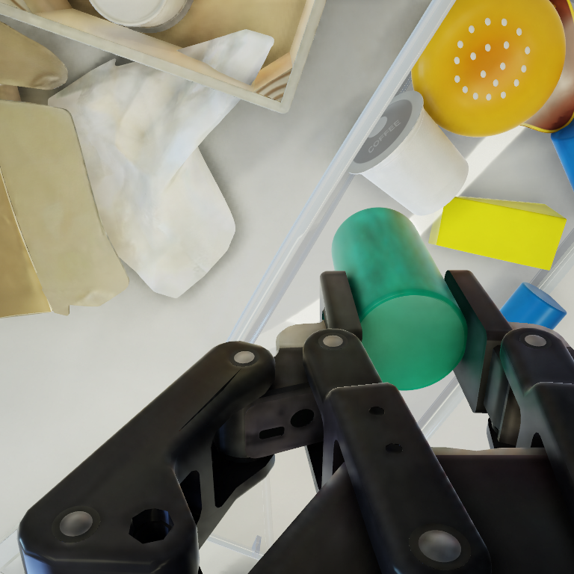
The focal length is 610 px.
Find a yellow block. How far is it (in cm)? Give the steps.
Location: (544, 226)
Opposite edges: (442, 214), (559, 240)
Span in the image = sqrt((559 - 442)**2 + (240 - 214)**2) = 120 px
Real span ~ 6.2 cm
Depth = focal length * real span / span in the image = 610 * 6.2 / 120 = 31.5 cm
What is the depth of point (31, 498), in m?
0.446
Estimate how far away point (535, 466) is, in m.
0.094
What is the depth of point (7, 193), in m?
0.291
